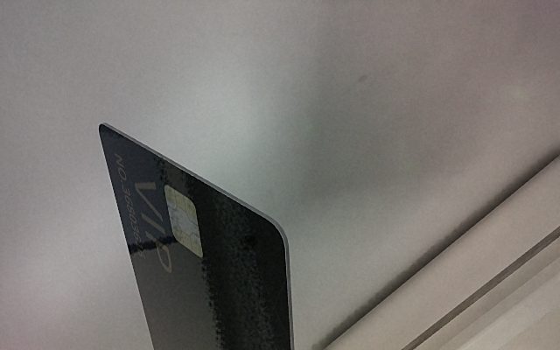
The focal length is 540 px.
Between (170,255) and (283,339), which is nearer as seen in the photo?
(283,339)

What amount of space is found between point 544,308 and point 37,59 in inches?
7.09

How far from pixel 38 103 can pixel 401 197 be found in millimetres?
137

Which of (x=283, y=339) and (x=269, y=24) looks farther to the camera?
(x=269, y=24)

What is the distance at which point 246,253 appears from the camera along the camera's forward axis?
8.4 centimetres

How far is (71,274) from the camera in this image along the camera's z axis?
218 mm

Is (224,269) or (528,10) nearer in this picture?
(224,269)

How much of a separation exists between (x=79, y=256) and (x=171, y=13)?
103 mm

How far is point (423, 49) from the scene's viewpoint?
18.1 centimetres

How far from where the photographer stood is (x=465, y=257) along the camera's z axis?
18.6 centimetres

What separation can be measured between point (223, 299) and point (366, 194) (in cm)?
11.1

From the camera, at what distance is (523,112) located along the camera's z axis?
18.6 centimetres

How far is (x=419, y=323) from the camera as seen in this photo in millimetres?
177

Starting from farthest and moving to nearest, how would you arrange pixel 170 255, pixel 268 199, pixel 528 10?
1. pixel 268 199
2. pixel 528 10
3. pixel 170 255

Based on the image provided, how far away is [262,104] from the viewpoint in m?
0.19

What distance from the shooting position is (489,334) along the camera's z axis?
0.468 ft

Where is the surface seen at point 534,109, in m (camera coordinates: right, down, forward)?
(0.087, -0.022, 0.185)

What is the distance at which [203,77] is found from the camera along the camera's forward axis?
19.0 centimetres

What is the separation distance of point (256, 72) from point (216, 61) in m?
0.01

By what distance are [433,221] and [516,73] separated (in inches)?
2.34

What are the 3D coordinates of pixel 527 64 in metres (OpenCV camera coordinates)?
(0.083, -0.037, 0.181)

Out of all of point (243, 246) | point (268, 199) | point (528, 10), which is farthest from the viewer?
point (268, 199)

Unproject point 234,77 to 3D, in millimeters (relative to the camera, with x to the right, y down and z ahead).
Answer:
(-16, -34, 189)
